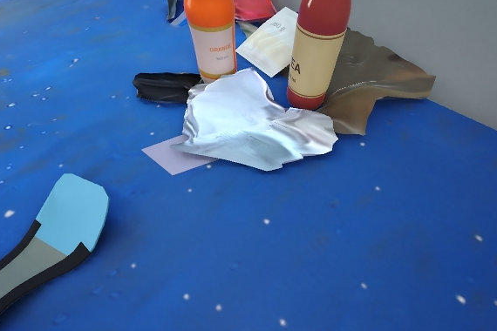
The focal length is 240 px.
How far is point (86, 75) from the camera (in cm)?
43.5
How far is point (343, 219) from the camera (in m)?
0.312
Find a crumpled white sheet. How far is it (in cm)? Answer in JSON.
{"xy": [255, 118], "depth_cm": 37.0}
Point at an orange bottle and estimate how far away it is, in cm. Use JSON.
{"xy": [213, 18], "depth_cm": 31.4}
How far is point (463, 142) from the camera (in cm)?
39.3
